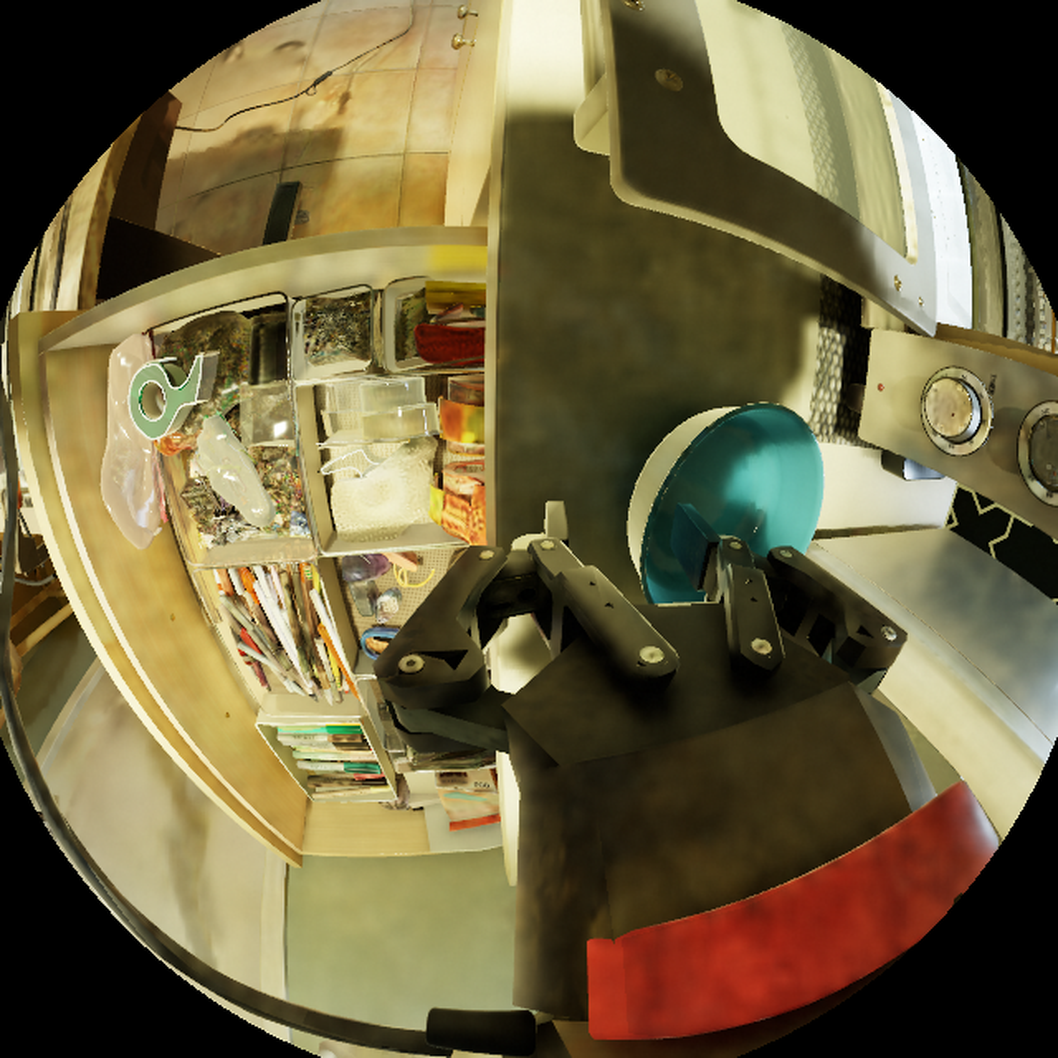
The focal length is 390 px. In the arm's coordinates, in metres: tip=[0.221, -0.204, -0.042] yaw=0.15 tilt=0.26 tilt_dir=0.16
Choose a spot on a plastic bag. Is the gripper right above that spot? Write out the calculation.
Plastic bag: pixel (124, 495)
Spot straight below the gripper: (601, 505)
Gap right in the image ≈ -0.362 m
Gap up in the image ≈ 0.009 m
Image right, in the arm's axes = (cos(yaw), sin(yaw)) = (cos(0.15), sin(0.15)) = (0.989, 0.149)
Image up, in the arm's axes = (-sin(yaw), cos(yaw)) = (-0.149, 0.989)
Move = gap right * image right + gap up * image up = -0.362 * (0.989, 0.149) + 0.009 * (-0.149, 0.989) = (-0.359, -0.045) m
Goal = tip + move = (0.221, -0.204) + (-0.359, -0.045) = (-0.138, -0.249) m
Length of the move = sqrt((-0.359)^2 + (-0.045)^2) = 0.362 m
Lined up (within 0.02 m)? 0.362 >= 0.02, so no
